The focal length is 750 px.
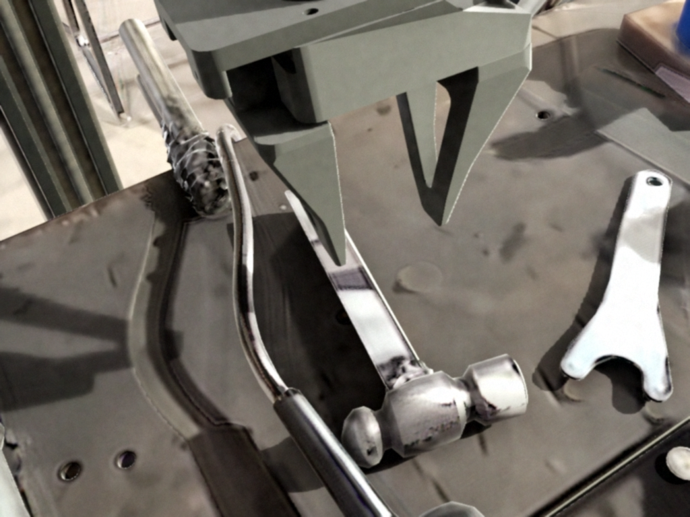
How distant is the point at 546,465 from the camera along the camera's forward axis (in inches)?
11.26

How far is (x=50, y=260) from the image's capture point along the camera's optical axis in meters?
0.366

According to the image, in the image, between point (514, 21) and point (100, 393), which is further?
point (100, 393)

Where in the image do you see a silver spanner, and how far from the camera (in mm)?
(616, 335), 314 mm

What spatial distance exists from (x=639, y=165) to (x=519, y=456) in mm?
182

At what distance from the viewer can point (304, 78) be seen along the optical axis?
0.191 metres

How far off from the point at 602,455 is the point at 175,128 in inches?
10.51

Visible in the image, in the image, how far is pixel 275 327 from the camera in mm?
334

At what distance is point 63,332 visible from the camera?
33.7 centimetres

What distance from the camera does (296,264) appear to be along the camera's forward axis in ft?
1.172

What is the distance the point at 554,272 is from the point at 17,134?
0.667 m

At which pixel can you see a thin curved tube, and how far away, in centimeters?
[244,277], 31.1 centimeters

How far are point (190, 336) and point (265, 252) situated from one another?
0.057 metres

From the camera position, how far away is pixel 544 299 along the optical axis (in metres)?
0.337

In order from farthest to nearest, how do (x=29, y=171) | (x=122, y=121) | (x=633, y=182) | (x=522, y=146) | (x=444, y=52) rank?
(x=122, y=121), (x=29, y=171), (x=522, y=146), (x=633, y=182), (x=444, y=52)

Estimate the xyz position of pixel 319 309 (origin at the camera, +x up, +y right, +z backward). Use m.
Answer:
(-0.023, -0.011, -0.339)

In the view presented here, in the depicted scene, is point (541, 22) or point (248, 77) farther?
point (541, 22)

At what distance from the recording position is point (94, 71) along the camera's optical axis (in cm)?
179.0

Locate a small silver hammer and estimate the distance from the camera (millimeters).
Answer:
(430, 423), 270 millimeters

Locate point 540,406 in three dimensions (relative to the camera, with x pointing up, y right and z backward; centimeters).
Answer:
(-5.9, 7.8, -30.2)
